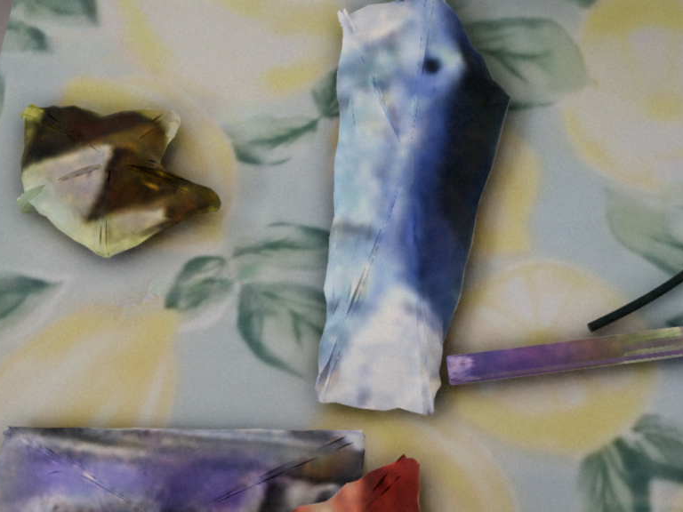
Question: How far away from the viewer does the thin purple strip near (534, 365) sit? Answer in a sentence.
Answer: In camera coordinates, the thin purple strip near (534, 365) has a depth of 591 mm.

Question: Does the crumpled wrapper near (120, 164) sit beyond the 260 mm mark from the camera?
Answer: yes

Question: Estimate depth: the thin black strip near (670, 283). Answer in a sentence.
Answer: The z-distance from the camera to the thin black strip near (670, 283) is 606 mm.

